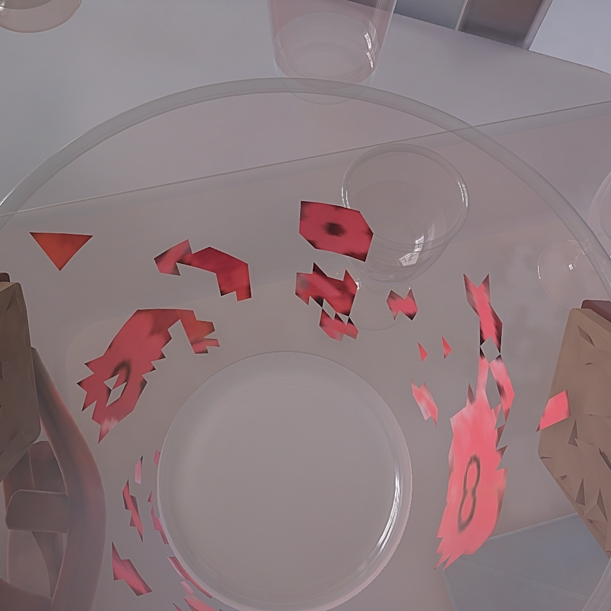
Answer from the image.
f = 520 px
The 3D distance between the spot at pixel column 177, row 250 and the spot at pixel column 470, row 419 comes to 5.7 cm.
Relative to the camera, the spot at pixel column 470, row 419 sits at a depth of 9.0 cm.
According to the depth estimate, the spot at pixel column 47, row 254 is 6.3 cm from the camera.
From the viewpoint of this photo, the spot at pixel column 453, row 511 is 9.1 cm away.
